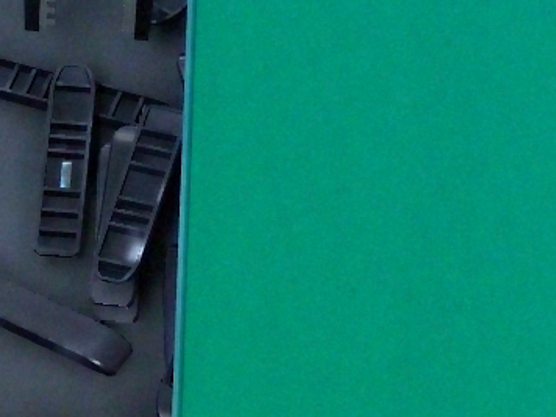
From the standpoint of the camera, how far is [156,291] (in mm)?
1230

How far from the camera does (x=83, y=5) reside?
4.246 ft

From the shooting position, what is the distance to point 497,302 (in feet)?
2.009

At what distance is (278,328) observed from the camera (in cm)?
60.7

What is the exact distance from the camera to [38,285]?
1.229 metres

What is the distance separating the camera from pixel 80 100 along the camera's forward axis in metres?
1.264

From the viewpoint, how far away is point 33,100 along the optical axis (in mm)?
1266

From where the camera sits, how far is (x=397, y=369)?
1.982ft

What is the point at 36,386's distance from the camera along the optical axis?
47.54 inches
